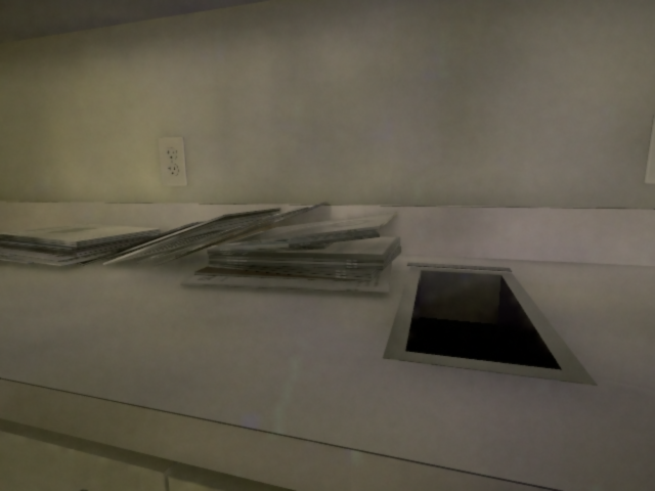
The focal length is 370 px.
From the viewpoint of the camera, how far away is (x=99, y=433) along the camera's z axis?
28.1 cm

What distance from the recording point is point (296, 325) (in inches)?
15.89

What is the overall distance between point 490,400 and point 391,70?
2.150ft

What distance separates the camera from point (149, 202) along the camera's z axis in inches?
37.50

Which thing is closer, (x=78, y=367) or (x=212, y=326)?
(x=78, y=367)

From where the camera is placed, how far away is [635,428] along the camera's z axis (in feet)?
0.77

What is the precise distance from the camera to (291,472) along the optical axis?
9.28 inches

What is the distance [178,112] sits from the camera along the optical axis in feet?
2.90

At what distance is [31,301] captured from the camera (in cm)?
49.6

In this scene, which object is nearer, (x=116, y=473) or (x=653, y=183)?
(x=116, y=473)

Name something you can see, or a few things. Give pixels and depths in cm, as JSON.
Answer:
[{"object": "thick grey magazine", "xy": [288, 270], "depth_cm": 56.9}, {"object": "thin book", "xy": [81, 237], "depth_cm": 73.0}]

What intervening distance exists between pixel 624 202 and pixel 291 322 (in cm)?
64.7

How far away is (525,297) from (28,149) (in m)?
1.28

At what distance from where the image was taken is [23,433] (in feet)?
1.02

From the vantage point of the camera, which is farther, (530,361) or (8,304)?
(8,304)

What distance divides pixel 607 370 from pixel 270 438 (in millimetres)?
277

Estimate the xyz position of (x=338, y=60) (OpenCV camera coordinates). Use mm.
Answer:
(22, -380, 757)

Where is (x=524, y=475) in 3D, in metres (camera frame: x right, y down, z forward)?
(0.107, 0.124, 0.199)
